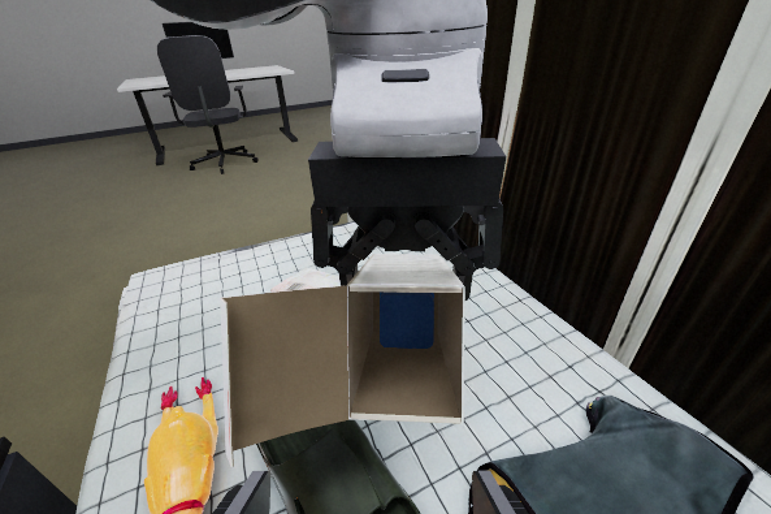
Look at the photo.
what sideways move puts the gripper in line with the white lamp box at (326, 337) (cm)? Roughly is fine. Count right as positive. -3
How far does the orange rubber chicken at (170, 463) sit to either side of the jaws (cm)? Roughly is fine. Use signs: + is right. -21
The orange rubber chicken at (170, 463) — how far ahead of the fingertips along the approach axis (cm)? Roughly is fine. 22
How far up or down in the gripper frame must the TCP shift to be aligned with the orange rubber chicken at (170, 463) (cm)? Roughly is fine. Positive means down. 10
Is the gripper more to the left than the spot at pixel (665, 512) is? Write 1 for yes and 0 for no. 1
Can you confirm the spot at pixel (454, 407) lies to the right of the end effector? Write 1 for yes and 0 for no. 1
